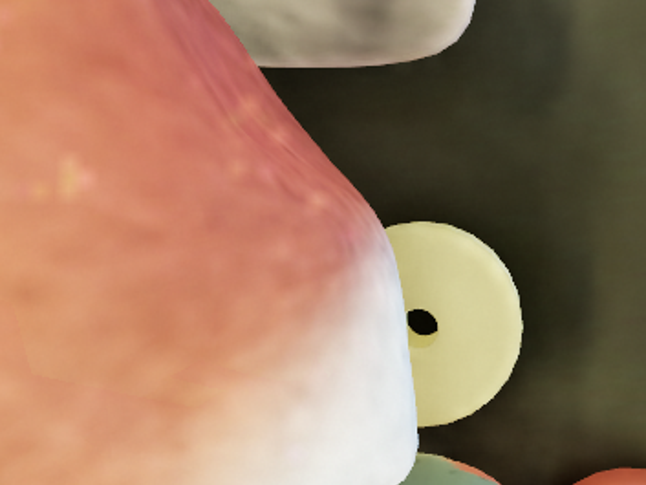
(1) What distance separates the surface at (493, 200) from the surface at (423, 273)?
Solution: Approximately 2.1 cm.
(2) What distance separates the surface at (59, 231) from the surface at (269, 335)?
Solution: Approximately 2.3 cm.
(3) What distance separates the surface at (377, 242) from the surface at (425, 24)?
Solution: Approximately 3.4 cm.
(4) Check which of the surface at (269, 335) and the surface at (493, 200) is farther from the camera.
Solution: My answer is the surface at (493, 200).
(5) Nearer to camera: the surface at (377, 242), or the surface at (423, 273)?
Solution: The surface at (377, 242) is nearer.
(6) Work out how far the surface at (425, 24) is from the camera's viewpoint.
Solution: The surface at (425, 24) sits about 10.0 cm away.
